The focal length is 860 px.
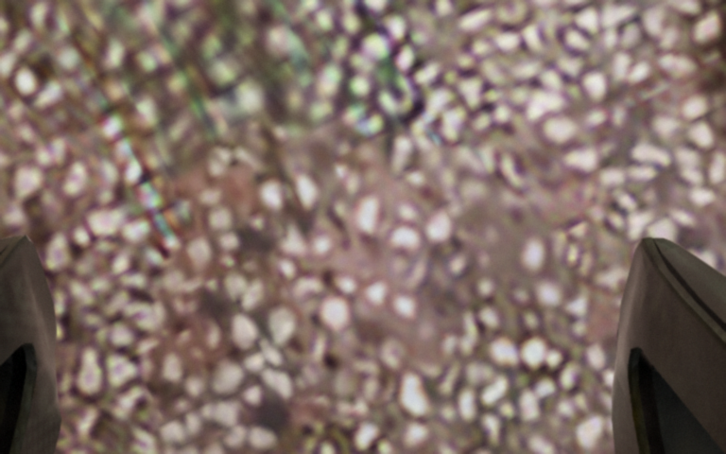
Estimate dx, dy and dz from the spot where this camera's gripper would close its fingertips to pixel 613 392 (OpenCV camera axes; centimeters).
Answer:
(3.2, 1.2, 0.0)

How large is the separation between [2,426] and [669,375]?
67mm

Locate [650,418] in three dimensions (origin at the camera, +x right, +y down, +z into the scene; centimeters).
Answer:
(3.0, 2.0, 9.1)

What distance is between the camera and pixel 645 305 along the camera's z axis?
88 mm

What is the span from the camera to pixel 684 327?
78mm

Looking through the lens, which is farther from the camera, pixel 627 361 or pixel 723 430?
pixel 627 361

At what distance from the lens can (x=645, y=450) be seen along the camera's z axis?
0.286 ft

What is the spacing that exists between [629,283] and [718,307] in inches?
0.81

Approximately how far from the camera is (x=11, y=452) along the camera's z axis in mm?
88

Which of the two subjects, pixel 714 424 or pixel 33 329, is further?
pixel 33 329

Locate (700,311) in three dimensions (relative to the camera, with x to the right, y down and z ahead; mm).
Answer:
(30, 7, 76)

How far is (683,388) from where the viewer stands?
0.078 meters

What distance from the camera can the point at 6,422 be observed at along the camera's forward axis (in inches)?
3.54

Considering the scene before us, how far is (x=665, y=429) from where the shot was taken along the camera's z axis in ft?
0.289

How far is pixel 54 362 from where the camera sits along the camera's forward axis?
3.96 inches

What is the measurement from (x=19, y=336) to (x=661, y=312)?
64mm

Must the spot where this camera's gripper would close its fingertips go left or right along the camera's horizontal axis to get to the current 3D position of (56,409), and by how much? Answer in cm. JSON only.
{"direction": "left", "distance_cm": 3.1}

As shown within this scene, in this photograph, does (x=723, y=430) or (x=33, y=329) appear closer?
(x=723, y=430)

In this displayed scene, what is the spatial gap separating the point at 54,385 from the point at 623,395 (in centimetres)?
6.3

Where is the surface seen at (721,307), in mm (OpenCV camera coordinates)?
(32, 7, 77)

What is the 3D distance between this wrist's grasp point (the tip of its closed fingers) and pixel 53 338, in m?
0.034

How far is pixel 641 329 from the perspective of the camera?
0.289 ft
